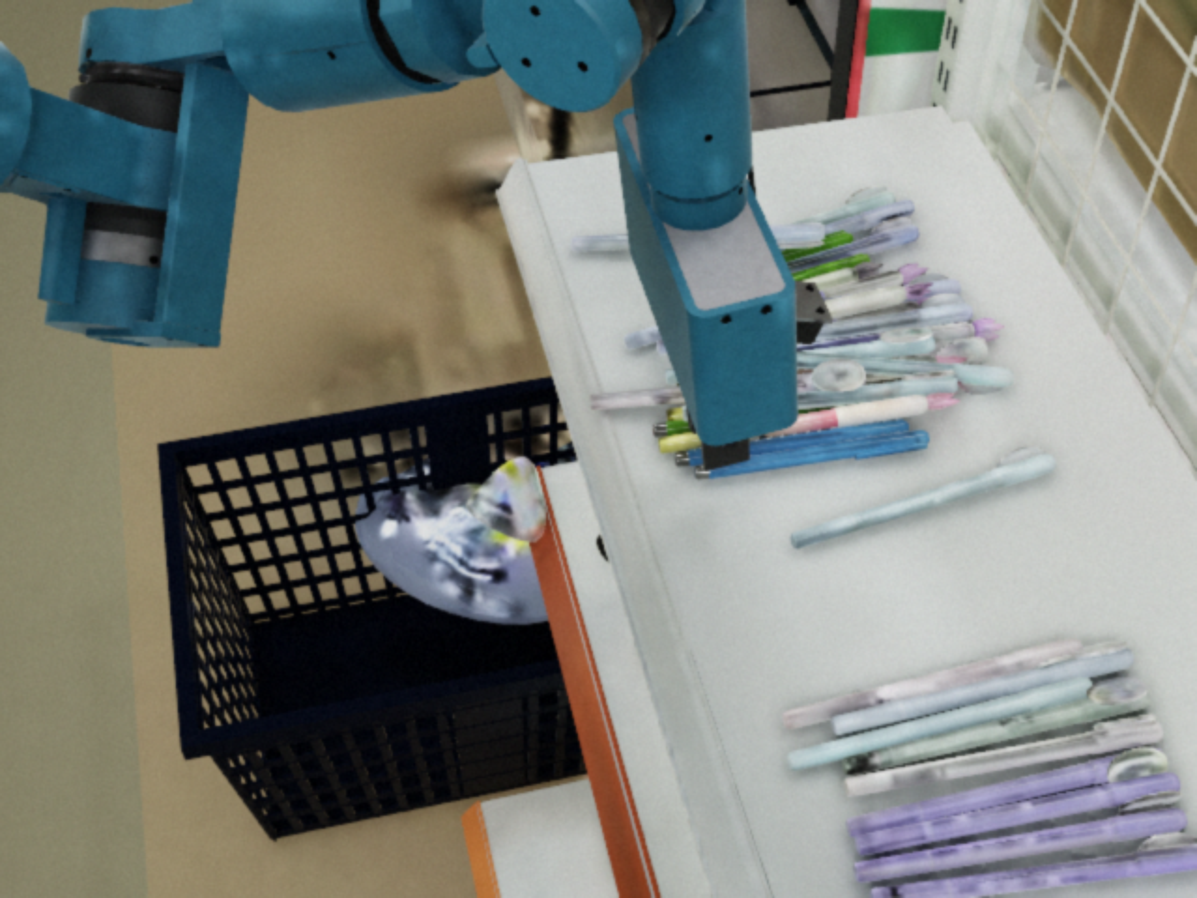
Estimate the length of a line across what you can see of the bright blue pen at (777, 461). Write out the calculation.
True span ≈ 12.8 cm
Opposite edges: (694, 474), (929, 438)
Span in the image = sqrt((929 - 694)^2 + (474 - 438)^2) = 238 px
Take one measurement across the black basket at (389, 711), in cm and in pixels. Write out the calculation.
True span ≈ 41.9 cm
Opposite edges: (346, 411), (414, 809)
Span in the image = sqrt((414 - 346)^2 + (809 - 411)^2) = 404 px
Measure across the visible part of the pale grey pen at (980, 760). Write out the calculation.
True span ≈ 15.1 cm
Opposite edges: (843, 786), (1161, 726)
Span in the image = sqrt((1161 - 843)^2 + (786 - 726)^2) = 324 px
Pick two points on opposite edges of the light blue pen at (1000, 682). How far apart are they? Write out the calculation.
True span ≈ 15.0 cm
Opposite edges: (830, 722), (1131, 652)
Span in the image = sqrt((1131 - 830)^2 + (722 - 652)^2) = 309 px
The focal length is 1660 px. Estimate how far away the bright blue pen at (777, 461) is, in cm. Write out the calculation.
Distance = focal length * true span / span in the image = 1660 * 12.8 / 238 = 89.3 cm
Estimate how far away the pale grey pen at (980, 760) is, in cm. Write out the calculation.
Distance = focal length * true span / span in the image = 1660 * 15.1 / 324 = 77.4 cm
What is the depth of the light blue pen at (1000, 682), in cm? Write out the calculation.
Distance = focal length * true span / span in the image = 1660 * 15.0 / 309 = 80.6 cm
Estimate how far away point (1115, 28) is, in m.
0.93
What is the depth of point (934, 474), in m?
0.88
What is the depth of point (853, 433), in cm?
88.9
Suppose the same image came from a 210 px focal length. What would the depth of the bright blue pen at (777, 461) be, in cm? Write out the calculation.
Distance = focal length * true span / span in the image = 210 * 12.8 / 238 = 11.3 cm
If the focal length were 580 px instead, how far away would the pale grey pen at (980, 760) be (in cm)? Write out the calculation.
Distance = focal length * true span / span in the image = 580 * 15.1 / 324 = 27.0 cm
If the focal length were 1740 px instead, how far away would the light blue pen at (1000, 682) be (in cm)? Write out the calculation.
Distance = focal length * true span / span in the image = 1740 * 15.0 / 309 = 84.5 cm
